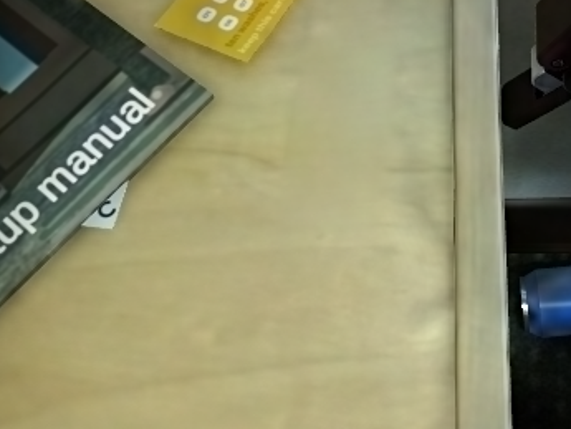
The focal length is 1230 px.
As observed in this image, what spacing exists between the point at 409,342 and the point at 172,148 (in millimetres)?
142

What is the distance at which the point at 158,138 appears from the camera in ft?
1.774

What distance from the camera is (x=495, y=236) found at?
0.484 m

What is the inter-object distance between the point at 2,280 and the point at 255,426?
0.130m

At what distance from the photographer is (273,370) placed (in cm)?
48.1

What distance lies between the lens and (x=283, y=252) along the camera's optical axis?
1.656ft

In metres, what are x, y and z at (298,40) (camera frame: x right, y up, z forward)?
(0.006, 0.078, 0.555)

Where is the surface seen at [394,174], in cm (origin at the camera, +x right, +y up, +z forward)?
(4.5, 1.6, 51.1)

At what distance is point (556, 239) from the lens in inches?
48.16

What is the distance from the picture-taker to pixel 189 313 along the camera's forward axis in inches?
19.73

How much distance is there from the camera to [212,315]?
0.498 meters

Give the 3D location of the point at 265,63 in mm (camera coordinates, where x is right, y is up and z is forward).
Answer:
(-9, 67, 553)

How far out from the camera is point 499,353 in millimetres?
461

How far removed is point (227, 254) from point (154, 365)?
0.055 meters

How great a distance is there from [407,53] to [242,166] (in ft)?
0.288

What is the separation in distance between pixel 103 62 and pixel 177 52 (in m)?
0.034

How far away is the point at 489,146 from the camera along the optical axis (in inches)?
19.84
